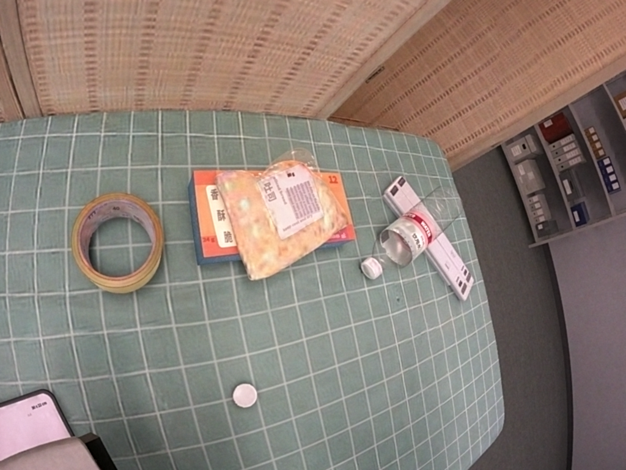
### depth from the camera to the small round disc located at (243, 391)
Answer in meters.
I'd say 0.315m.

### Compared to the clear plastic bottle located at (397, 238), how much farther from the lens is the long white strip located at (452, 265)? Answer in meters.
By about 0.115m.

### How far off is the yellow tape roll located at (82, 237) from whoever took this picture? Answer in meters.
Roughly 0.245m.

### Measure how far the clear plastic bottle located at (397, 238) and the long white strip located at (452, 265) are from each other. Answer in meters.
Roughly 0.191m.

